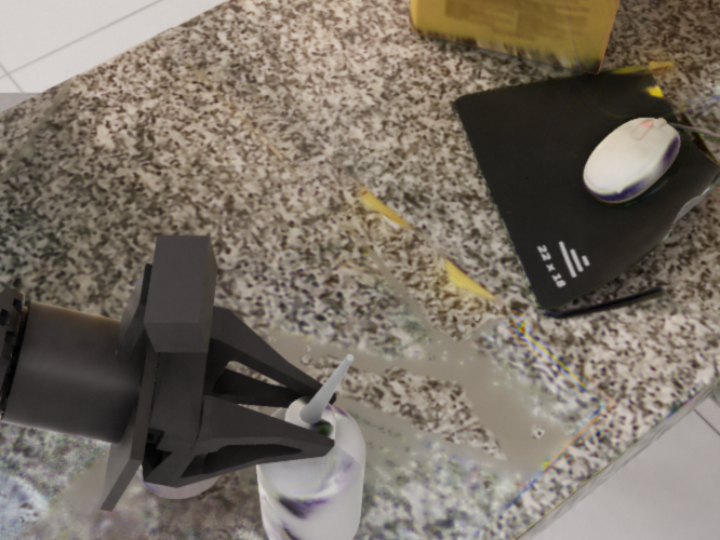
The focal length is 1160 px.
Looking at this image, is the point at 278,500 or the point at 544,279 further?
the point at 544,279

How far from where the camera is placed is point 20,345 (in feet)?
1.734

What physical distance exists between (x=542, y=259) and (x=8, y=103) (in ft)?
3.054

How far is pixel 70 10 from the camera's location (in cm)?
198.1

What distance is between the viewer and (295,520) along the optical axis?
0.611 m

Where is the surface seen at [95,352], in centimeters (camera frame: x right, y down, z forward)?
(-11.8, 3.7, 51.8)

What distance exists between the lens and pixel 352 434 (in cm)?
59.7

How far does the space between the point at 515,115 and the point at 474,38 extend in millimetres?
81

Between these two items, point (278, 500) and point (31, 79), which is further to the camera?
point (31, 79)

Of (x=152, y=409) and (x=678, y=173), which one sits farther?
(x=678, y=173)

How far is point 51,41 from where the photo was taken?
1939 millimetres

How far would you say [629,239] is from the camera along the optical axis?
2.785 ft

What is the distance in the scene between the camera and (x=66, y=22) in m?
1.965

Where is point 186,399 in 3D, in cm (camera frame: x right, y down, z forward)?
(-7.8, 5.8, 52.1)

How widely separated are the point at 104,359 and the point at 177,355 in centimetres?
3.4

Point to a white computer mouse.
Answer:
[637,169]

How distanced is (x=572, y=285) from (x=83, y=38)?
52.53 inches

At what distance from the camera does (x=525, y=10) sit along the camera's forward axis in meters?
0.922
